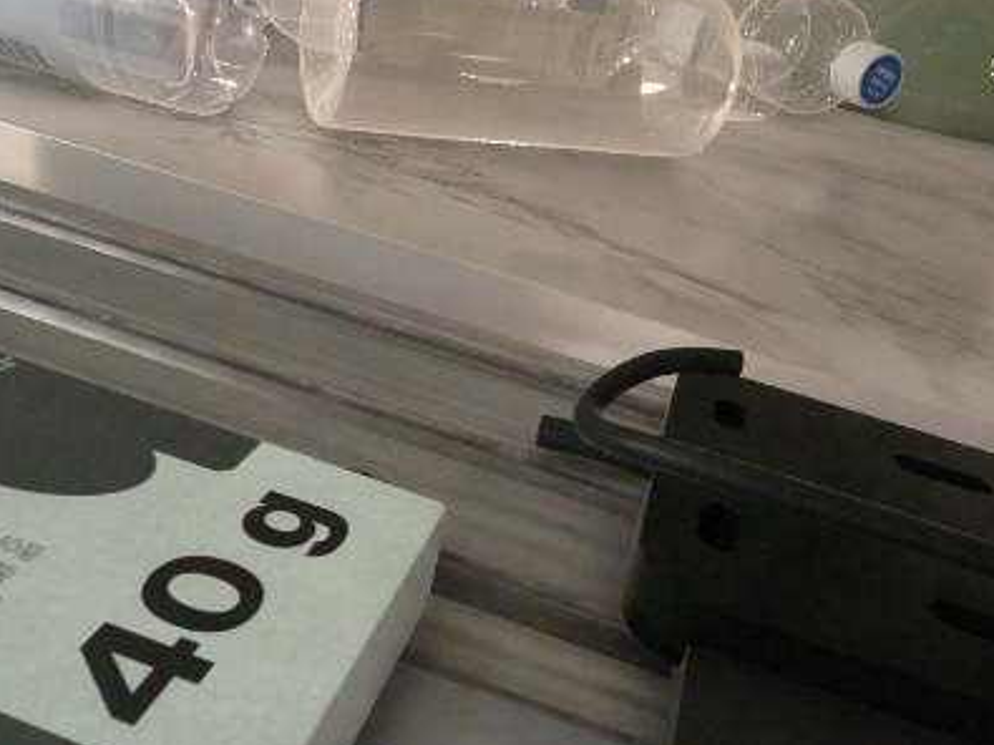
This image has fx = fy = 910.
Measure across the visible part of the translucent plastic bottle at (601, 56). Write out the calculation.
True size ≈ 18.0 cm
Opposite edges: (299, 23), (789, 77)
Apparent size = √((789 − 299)² + (77 − 23)²) = 493 px
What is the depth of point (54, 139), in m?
0.233
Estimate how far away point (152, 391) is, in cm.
14.3
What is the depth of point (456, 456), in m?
0.156
